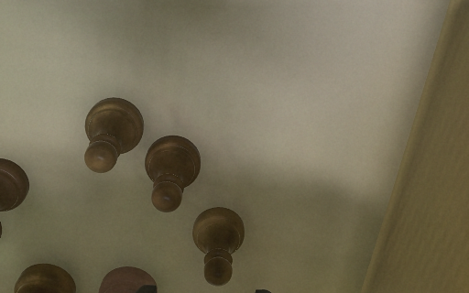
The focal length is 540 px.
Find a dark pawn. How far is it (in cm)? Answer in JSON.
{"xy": [222, 236], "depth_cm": 13.0}
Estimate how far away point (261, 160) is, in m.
0.13
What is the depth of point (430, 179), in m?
0.11
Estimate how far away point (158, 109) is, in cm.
12.5
